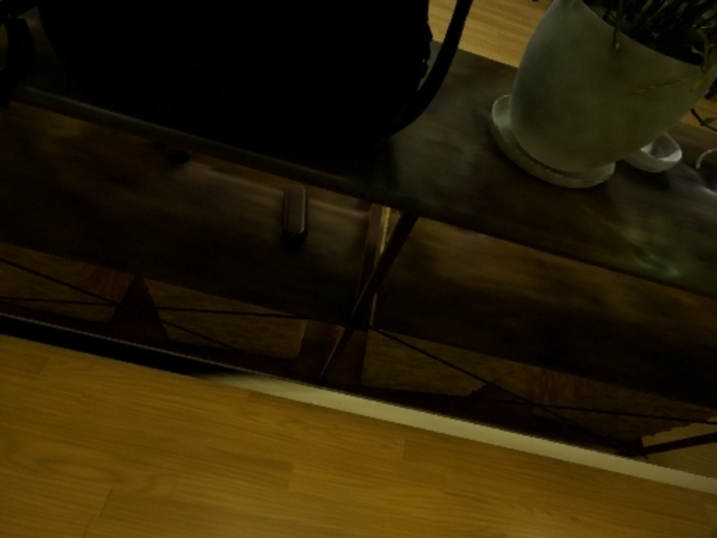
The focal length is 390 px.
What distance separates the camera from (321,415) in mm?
1019

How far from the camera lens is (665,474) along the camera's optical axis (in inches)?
41.10

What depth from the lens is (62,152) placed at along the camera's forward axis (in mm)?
729

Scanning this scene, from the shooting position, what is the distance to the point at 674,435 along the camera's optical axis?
1.236 m

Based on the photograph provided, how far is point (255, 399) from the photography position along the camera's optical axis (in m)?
1.002

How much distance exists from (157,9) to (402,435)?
1.015 meters

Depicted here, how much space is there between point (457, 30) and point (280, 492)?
95.6cm

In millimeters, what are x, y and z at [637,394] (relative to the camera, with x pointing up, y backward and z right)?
(-269, -846, 599)

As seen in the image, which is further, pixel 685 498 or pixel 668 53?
pixel 685 498

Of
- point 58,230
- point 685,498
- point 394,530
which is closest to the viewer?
point 58,230

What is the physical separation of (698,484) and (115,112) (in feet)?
5.052

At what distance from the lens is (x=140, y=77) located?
34.4 centimetres

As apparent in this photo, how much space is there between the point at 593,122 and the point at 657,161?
19.5cm

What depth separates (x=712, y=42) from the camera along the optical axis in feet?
1.284

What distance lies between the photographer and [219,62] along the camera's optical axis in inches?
12.33

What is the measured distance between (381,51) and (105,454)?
3.249 feet

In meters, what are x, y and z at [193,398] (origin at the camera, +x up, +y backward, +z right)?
(-0.319, -0.970, -0.405)

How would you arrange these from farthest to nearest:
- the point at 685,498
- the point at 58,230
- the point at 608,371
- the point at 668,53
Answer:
the point at 685,498 → the point at 608,371 → the point at 58,230 → the point at 668,53

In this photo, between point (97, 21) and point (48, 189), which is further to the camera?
point (48, 189)

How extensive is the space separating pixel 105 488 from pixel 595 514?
3.943ft

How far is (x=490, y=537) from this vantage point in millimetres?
961

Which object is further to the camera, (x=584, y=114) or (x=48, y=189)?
(x=48, y=189)

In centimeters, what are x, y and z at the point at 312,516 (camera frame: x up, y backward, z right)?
(-56.3, -89.8, -10.4)
